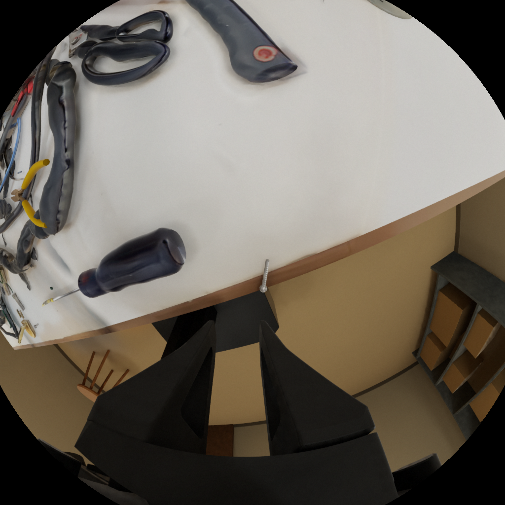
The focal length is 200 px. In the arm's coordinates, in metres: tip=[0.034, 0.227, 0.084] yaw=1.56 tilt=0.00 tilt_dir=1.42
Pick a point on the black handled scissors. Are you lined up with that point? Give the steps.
Black handled scissors: pixel (130, 76)
Spot straight below the gripper: (239, 284)
Error right in the picture ≈ -0.075 m
Error up in the picture ≈ 0.160 m
Picture right, in the arm's axes = (cos(yaw), sin(yaw)) = (cos(1.56), sin(1.56)) = (0.011, 1.000)
Picture up, in the arm's axes = (-sin(yaw), cos(yaw)) = (-1.000, 0.011)
Move = error right · picture right + error up · picture up = -0.075 · (0.011, 1.000) + 0.160 · (-1.000, 0.011) = (-0.161, -0.073) m
New position = tip + move = (0.034, 0.227) + (-0.161, -0.073) = (-0.127, 0.154) m
Distance to move = √((-0.161)² + (-0.073)²) = 0.177 m
Lined up (within 0.02 m)? 0.177 ≥ 0.02, so no
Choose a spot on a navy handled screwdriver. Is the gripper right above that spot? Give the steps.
Navy handled screwdriver: pixel (144, 252)
Spot straight below the gripper: (239, 284)
Error right in the picture ≈ -0.056 m
Error up in the picture ≈ 0.038 m
Picture right, in the arm's axes = (cos(yaw), sin(yaw)) = (cos(1.56), sin(1.56)) = (0.011, 1.000)
Picture up, in the arm's axes = (-sin(yaw), cos(yaw)) = (-1.000, 0.011)
Move = error right · picture right + error up · picture up = -0.056 · (0.011, 1.000) + 0.038 · (-1.000, 0.011) = (-0.039, -0.056) m
New position = tip + move = (0.034, 0.227) + (-0.039, -0.056) = (-0.005, 0.171) m
Distance to move = √((-0.039)² + (-0.056)²) = 0.068 m
Lined up (within 0.02 m)? 0.068 ≥ 0.02, so no
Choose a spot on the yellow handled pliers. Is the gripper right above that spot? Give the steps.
Yellow handled pliers: pixel (37, 222)
Spot straight below the gripper: (239, 284)
Error right in the picture ≈ -0.176 m
Error up in the picture ≈ 0.066 m
Picture right, in the arm's axes = (cos(yaw), sin(yaw)) = (cos(1.56), sin(1.56)) = (0.011, 1.000)
Picture up, in the arm's axes = (-sin(yaw), cos(yaw)) = (-1.000, 0.011)
Move = error right · picture right + error up · picture up = -0.176 · (0.011, 1.000) + 0.066 · (-1.000, 0.011) = (-0.068, -0.175) m
New position = tip + move = (0.034, 0.227) + (-0.068, -0.175) = (-0.034, 0.052) m
Distance to move = √((-0.068)² + (-0.175)²) = 0.188 m
Lined up (within 0.02 m)? 0.188 ≥ 0.02, so no
